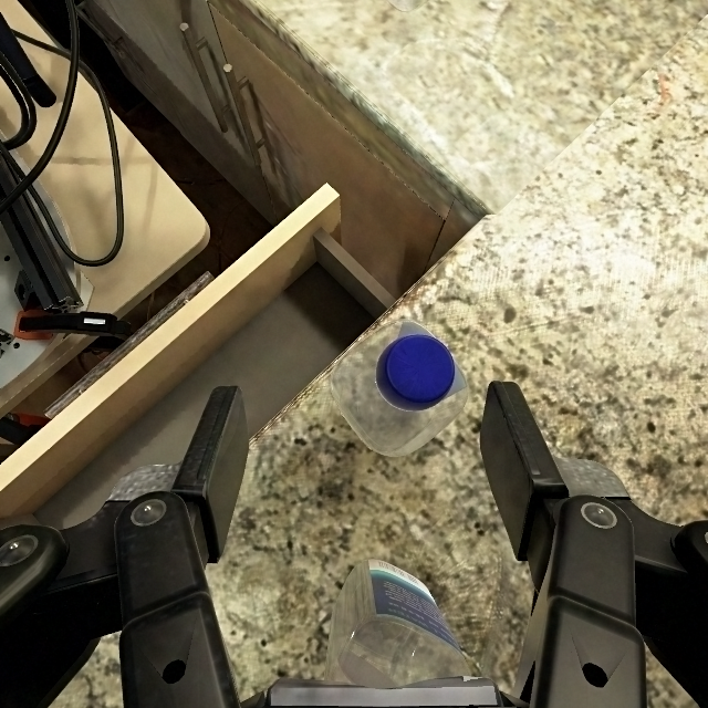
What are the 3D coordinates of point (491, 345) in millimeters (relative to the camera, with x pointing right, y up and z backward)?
(109, 7, -369)

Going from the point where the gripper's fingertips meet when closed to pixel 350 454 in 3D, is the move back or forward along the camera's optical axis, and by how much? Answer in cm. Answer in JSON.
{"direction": "forward", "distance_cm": 22.1}

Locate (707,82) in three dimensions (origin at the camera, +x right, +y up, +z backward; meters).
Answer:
(0.319, 0.245, -0.420)

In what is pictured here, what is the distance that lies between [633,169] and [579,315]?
0.472ft

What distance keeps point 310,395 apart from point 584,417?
0.695 ft

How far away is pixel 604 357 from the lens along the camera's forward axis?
368 mm

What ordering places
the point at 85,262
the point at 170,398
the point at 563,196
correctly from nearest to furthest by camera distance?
the point at 563,196
the point at 85,262
the point at 170,398

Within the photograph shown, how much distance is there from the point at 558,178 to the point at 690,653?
1.293ft

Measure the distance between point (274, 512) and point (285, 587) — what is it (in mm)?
52

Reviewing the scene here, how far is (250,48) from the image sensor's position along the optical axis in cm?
56.6

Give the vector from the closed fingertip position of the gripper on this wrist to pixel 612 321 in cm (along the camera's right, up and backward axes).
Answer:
(20.4, 4.0, -24.3)

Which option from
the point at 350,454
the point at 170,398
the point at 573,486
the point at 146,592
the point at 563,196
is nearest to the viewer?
the point at 146,592

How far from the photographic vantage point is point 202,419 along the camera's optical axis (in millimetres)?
106

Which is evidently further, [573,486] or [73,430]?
[73,430]

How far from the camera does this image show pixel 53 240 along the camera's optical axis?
0.457 metres

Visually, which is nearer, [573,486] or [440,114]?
[573,486]

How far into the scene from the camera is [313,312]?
20.05 inches

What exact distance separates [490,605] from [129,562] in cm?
32.5

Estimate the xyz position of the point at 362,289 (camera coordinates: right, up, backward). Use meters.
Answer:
(0.008, 0.064, -0.462)

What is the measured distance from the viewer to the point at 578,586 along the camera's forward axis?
6.9 centimetres

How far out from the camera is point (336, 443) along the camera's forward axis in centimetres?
35.3

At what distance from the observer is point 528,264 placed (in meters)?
0.383

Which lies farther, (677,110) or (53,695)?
(677,110)

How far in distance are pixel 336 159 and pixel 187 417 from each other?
0.373 meters

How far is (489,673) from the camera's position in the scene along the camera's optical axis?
32.2 centimetres

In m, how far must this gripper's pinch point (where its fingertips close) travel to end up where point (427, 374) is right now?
0.058

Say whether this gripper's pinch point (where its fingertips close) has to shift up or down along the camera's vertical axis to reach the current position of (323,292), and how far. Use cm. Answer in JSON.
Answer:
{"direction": "up", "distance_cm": 8.2}
